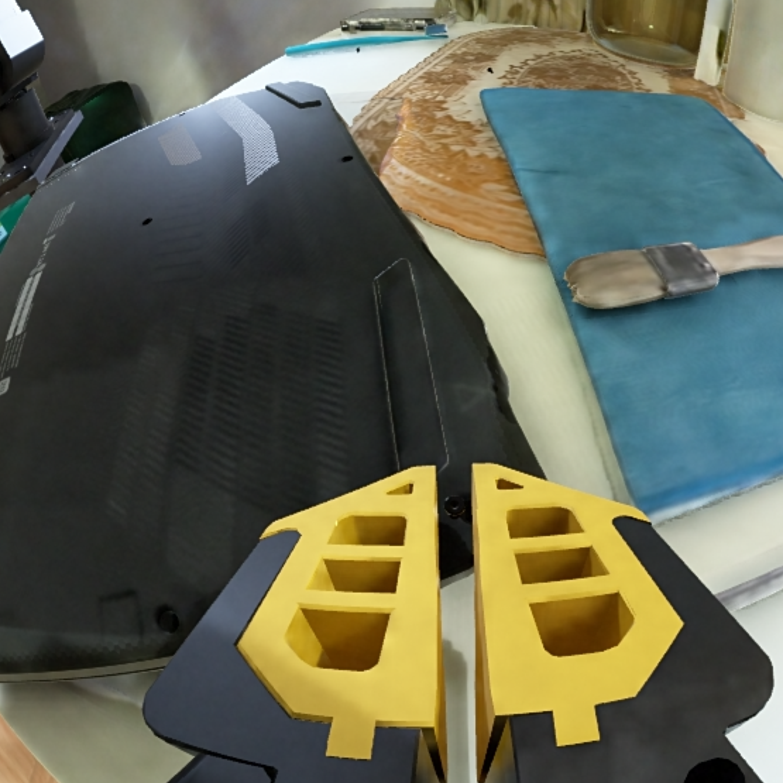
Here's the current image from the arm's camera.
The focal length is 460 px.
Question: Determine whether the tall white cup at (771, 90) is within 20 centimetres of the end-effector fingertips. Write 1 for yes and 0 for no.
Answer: 0

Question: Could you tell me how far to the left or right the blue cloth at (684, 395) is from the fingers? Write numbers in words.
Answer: Eight centimetres to the right

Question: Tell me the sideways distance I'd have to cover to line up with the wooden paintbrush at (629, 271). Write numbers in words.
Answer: Seven centimetres to the right

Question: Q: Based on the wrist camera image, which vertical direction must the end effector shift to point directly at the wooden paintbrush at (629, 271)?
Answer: Up

